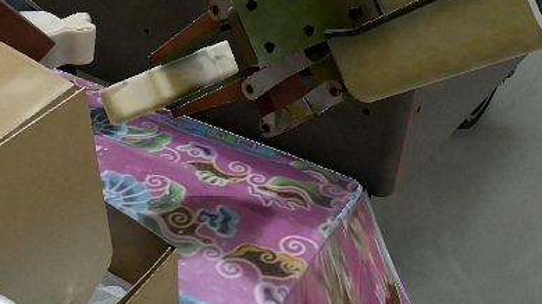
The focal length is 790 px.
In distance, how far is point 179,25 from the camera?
52.5cm

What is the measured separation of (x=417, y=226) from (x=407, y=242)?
0.028 m

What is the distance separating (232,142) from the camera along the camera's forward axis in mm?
520

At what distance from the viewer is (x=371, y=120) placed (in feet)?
1.557

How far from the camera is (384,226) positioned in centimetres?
77.8

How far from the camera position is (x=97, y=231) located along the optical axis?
286 mm

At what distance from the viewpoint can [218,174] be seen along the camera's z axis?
1.601 feet

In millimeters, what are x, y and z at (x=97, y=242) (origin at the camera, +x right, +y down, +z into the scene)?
(-64, 34, 289)

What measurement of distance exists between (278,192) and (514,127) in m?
0.565

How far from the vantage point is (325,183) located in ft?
1.609

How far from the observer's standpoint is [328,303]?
0.451 m

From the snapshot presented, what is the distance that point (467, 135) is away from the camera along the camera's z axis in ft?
3.079

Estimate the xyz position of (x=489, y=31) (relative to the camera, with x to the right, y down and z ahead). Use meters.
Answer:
(0.067, -0.038, 0.252)

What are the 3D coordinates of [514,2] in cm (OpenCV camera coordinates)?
(7.2, -4.5, 24.3)
